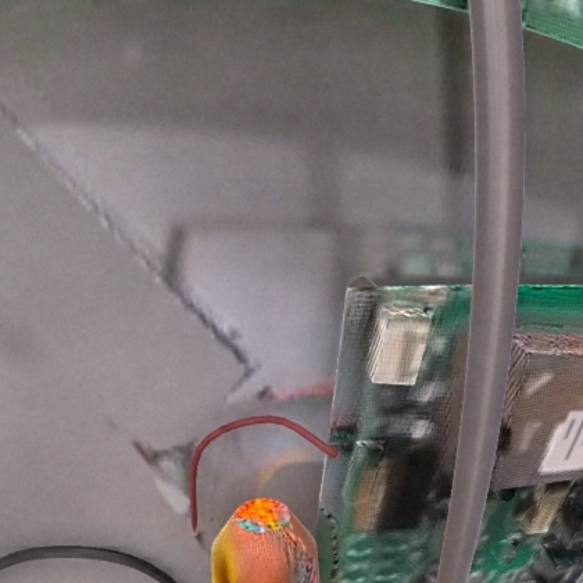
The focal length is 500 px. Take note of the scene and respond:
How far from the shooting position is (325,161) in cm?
10.1

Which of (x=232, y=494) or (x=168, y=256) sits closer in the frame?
(x=168, y=256)

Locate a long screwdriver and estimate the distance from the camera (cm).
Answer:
[494, 151], 5.7 cm

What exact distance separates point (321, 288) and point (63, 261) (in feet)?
0.185

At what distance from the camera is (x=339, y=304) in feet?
0.368

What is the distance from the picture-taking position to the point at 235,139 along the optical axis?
0.319 ft

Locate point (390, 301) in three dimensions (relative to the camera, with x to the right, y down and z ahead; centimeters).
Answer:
(1.9, 0.2, 9.5)

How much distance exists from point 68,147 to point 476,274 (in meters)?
0.080

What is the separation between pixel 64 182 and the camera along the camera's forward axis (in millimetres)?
95

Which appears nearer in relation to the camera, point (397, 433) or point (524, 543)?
point (397, 433)

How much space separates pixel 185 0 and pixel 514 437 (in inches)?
4.39

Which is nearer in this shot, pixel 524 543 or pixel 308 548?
pixel 308 548

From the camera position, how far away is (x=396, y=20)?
92 mm

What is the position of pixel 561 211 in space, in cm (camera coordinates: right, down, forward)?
(6.6, -2.1, 11.1)

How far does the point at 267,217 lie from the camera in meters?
0.103

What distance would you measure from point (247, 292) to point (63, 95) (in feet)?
0.188

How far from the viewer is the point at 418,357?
0.093m

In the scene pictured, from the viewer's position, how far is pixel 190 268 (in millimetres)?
105
